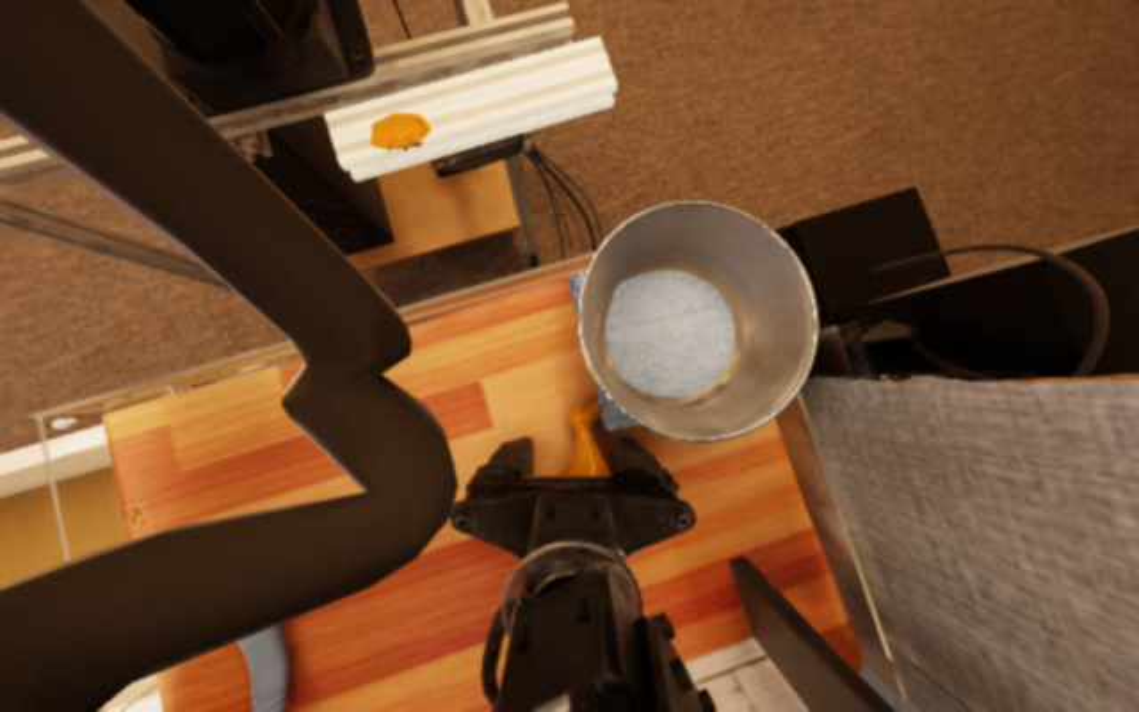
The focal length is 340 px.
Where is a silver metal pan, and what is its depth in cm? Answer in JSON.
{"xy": [737, 406], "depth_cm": 17.7}
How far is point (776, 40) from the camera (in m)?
0.817
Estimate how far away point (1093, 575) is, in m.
0.123
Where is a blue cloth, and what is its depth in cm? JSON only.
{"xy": [645, 331], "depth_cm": 20.3}
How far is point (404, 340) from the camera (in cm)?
2.4
